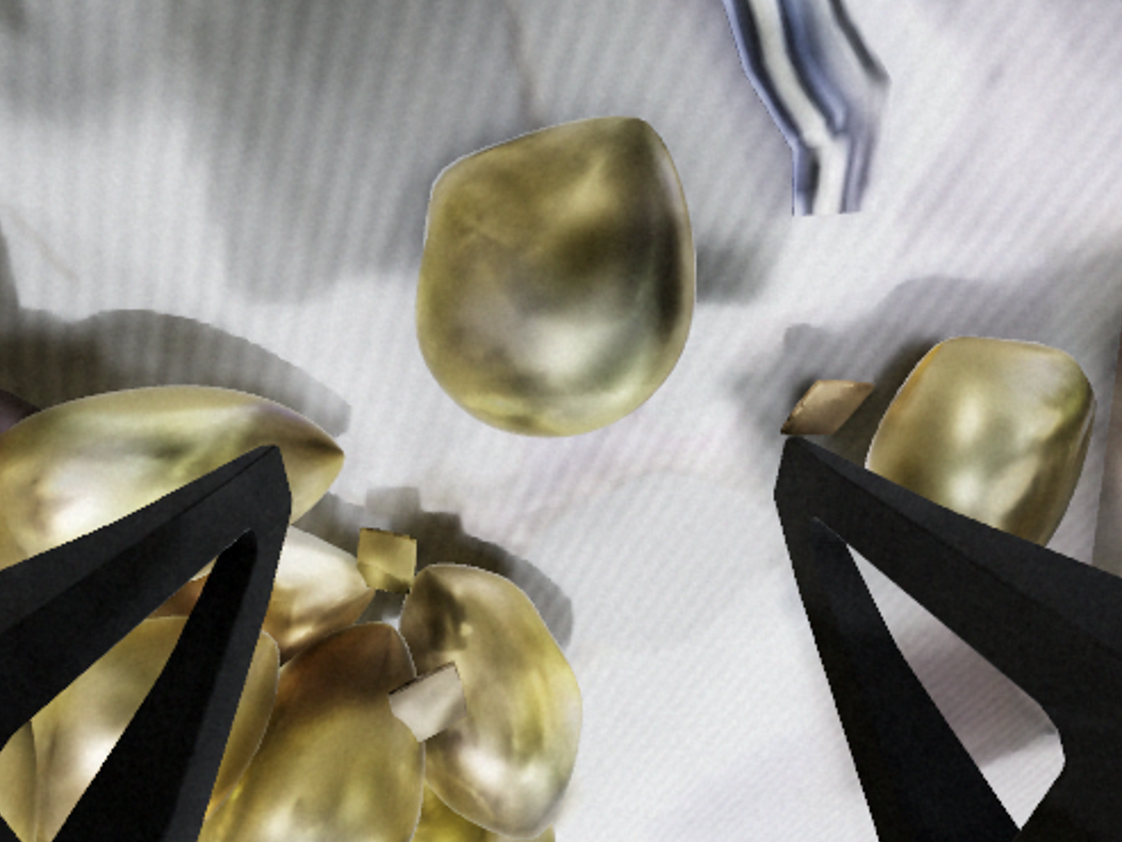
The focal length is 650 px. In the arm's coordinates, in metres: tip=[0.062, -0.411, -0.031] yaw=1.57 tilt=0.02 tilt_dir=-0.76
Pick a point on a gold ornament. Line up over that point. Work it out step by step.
Gold ornament: pixel (510, 322)
Where the gripper would land: (536, 361)
Offset right in the picture ~ -0.006 m
Offset up in the picture ~ 0.009 m
Picture right, in the arm's axes = (cos(yaw), sin(yaw)) = (cos(1.57), sin(1.57)) = (0.001, 1.000)
Picture up, in the arm's axes = (-sin(yaw), cos(yaw)) = (-1.000, 0.001)
Move = offset right * picture right + offset up * picture up = -0.006 * (0.001, 1.000) + 0.009 * (-1.000, 0.001) = (-0.009, -0.006) m
New position = tip + move = (0.062, -0.411) + (-0.009, -0.006) = (0.053, -0.417) m
Distance to move = sqrt((-0.009)**2 + (-0.006)**2) = 0.011 m
Lined up to begin with (within 0.02 m)? 0.011 < 0.02, so yes
